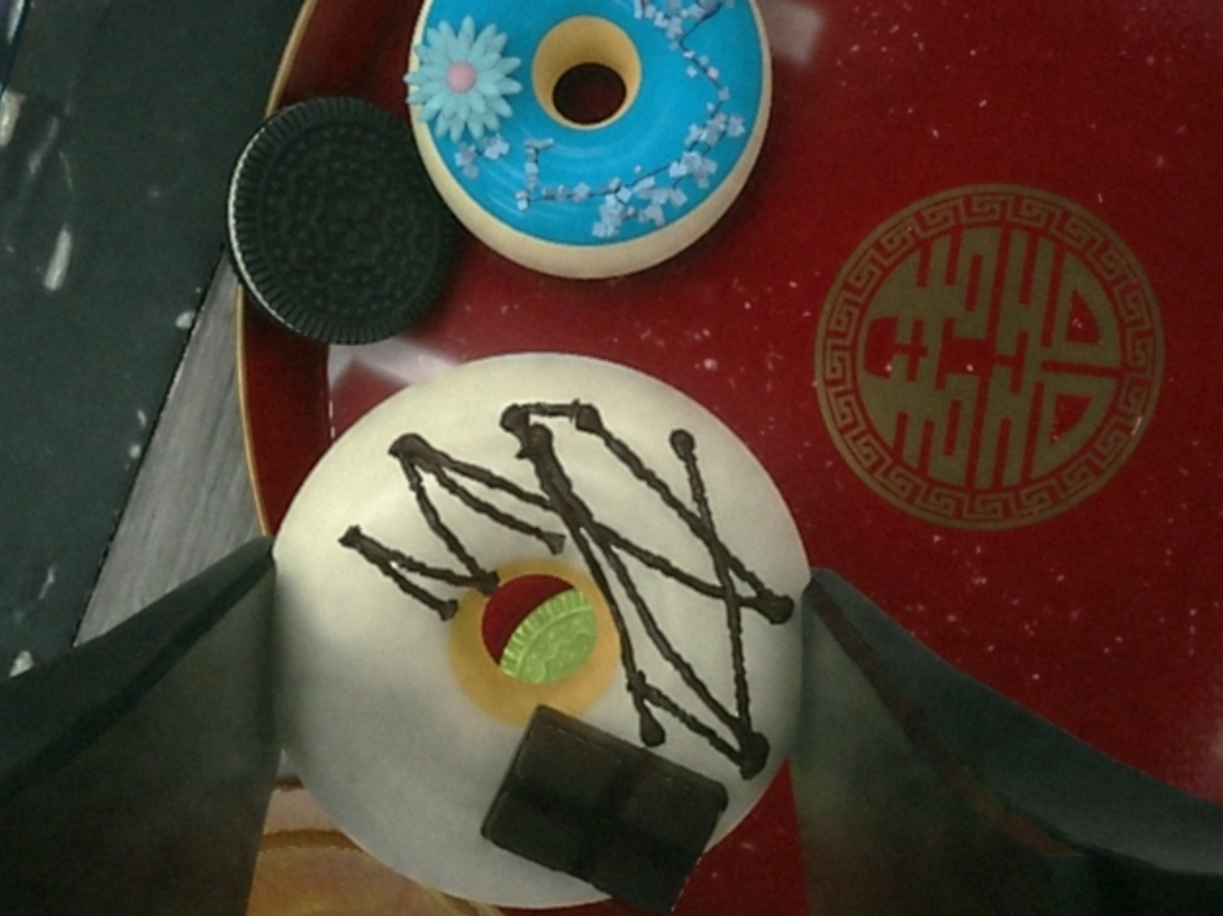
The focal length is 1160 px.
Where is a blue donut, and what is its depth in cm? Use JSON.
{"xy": [674, 82], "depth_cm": 20.8}
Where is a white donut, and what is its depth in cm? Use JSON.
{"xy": [540, 812], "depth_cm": 12.8}
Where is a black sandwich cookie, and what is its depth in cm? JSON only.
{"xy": [354, 218], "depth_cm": 22.4}
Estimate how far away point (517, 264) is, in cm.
24.5
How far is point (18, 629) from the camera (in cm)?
25.9
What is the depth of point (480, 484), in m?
0.13
